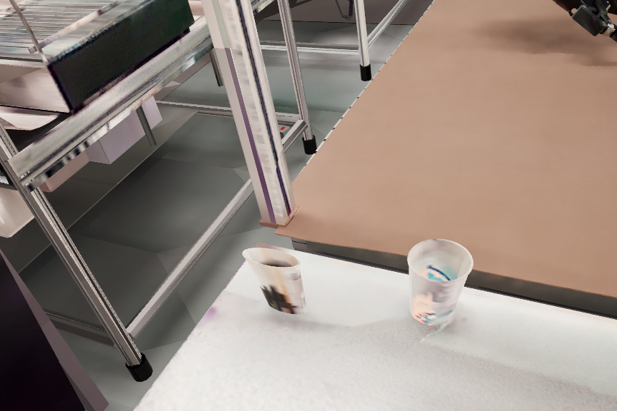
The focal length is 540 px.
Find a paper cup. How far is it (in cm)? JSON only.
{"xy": [428, 262], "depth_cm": 66.1}
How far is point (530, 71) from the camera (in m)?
1.086
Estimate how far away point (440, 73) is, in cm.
112.8
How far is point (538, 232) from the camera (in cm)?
73.5
